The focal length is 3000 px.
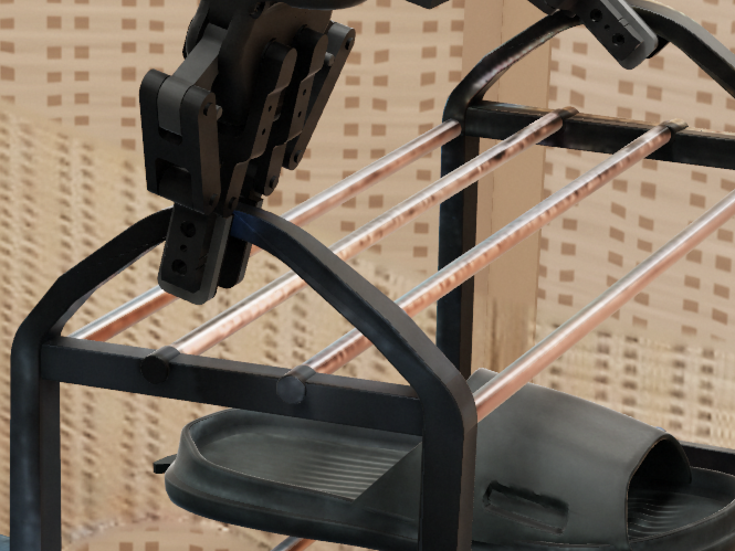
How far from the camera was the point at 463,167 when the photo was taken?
140.7cm

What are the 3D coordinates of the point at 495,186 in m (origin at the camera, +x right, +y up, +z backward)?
(0.095, 0.067, -2.234)

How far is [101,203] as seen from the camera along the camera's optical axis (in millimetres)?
2256

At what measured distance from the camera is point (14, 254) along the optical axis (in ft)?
7.451

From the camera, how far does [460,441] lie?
1.098 m

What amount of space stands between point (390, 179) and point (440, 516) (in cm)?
114.2

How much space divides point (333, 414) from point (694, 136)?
41.6cm

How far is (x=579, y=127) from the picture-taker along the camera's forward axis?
4.932 ft

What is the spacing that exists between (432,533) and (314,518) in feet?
0.920

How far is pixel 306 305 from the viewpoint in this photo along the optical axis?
2274 millimetres

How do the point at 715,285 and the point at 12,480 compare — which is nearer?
the point at 12,480

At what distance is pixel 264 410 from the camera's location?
1.132 m

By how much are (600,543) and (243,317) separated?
231 mm

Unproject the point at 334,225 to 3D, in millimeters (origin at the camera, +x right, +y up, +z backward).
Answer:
(-25, 37, -2254)

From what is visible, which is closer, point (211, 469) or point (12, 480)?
point (12, 480)

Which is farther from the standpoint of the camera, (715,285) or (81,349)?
(715,285)

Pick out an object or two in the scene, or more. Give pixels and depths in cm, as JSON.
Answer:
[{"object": "shoe rack", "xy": [155, 371], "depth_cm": 114.5}]

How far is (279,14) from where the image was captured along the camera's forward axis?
3.530 feet
